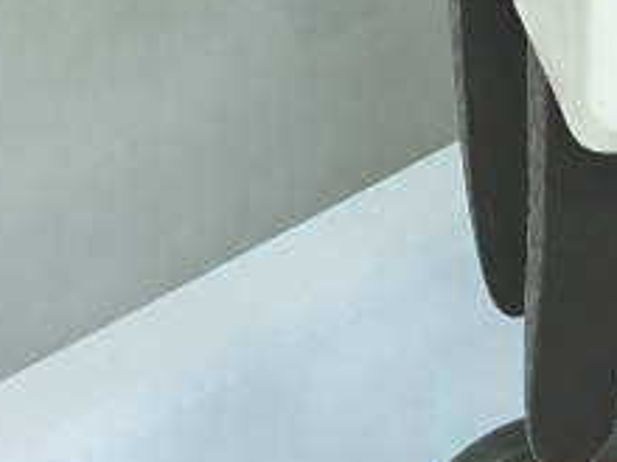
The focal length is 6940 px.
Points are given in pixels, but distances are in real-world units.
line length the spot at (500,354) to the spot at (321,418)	0.06m
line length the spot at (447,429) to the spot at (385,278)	0.04m
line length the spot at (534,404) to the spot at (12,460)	0.23m
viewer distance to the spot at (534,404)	1.24m
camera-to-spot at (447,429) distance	1.53m
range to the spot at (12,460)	1.45m
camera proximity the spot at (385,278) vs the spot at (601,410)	the spot at (601,410)
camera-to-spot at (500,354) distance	1.54m
